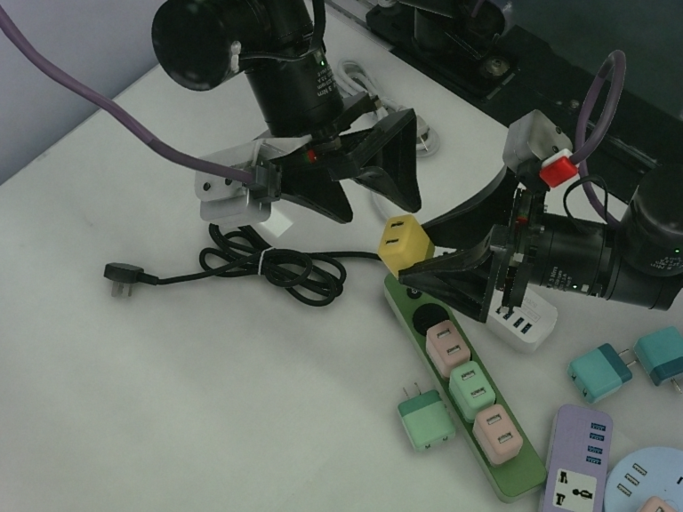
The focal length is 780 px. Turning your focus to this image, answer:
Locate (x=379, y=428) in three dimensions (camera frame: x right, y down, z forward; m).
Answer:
(0.037, 0.167, 0.756)

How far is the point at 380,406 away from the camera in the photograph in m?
0.767

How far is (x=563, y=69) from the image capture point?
0.954 metres

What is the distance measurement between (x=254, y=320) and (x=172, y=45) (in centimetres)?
40.1

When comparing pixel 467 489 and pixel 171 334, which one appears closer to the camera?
pixel 467 489

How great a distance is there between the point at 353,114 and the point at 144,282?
1.255 feet

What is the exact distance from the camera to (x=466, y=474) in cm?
72.9

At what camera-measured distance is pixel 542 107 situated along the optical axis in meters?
0.933

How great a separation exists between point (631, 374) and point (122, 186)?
23.46 inches

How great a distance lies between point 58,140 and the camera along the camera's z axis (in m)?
1.013

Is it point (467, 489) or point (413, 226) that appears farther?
point (467, 489)

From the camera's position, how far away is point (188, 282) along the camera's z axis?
2.794ft

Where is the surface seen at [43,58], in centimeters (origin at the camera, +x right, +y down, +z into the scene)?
(-15.6, -10.3, 40.8)

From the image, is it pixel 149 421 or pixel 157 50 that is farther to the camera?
pixel 149 421

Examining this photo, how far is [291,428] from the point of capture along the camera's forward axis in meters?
0.763

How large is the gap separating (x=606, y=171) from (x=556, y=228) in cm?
33.9

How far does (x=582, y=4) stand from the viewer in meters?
1.005
